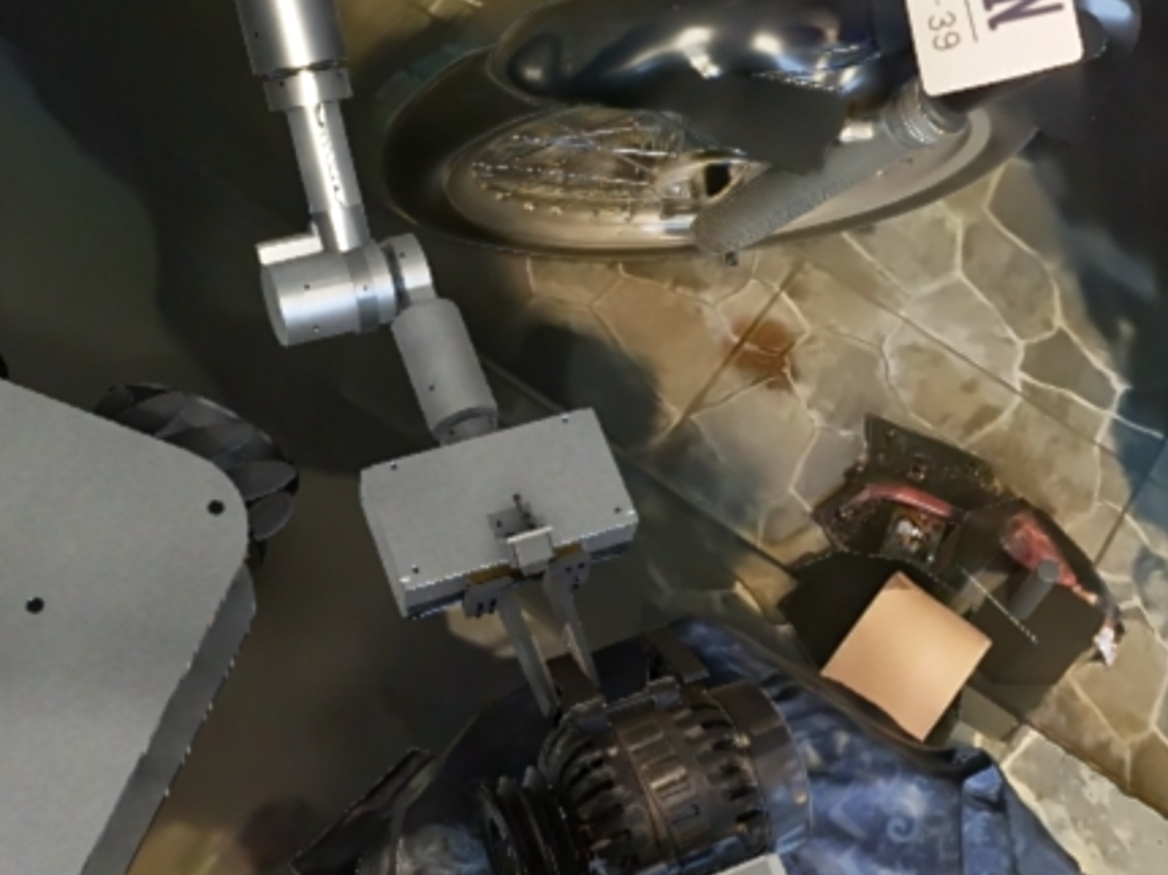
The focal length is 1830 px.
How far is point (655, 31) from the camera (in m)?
1.38
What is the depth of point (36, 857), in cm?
120.9
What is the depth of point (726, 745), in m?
1.05
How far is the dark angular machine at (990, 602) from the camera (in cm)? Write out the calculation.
Physical size ≈ 29.3 cm
Edges: (831, 537), (1110, 652)
Size in pixels = √((1110 − 831)² + (652 − 537)²) = 302 px
Distance = focal length × physical size / size in pixels = 1830 × 29.3 / 302 = 177.5 cm
